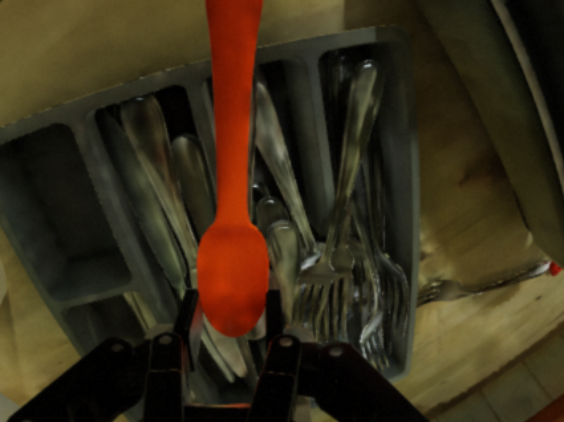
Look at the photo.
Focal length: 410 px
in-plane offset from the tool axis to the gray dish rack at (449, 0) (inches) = right 3.9, then up 5.7
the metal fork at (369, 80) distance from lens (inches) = 8.4
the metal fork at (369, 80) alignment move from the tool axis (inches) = right 2.9, then up 4.0
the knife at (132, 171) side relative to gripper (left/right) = left
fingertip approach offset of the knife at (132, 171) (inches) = 2.5
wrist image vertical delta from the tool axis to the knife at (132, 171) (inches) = up 1.9
